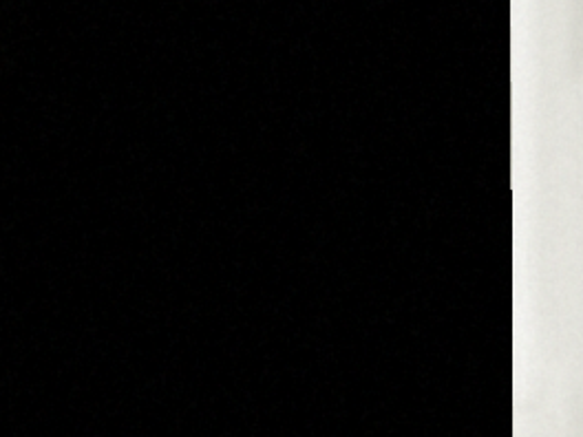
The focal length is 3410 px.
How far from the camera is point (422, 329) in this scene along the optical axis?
360.0 cm

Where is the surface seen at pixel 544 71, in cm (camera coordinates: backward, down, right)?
(-339.9, -14.7, 25.3)

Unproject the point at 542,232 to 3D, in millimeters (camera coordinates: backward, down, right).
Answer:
(-3493, 15, 257)

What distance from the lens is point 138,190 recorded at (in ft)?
11.190

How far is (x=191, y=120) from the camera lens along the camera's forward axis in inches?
133.62

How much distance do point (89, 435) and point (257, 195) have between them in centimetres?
30.9

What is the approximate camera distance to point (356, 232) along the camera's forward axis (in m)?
3.518

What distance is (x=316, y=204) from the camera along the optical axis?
3.487 metres

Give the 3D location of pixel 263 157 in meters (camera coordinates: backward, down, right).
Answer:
(-3.441, -0.061, -0.028)

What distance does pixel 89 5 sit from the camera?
129.93 inches

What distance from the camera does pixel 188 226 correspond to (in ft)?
11.314

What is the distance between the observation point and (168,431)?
11.655ft

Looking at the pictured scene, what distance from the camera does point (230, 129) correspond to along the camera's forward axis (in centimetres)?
341.4

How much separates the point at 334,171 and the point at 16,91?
357 mm

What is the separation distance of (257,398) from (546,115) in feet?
1.445
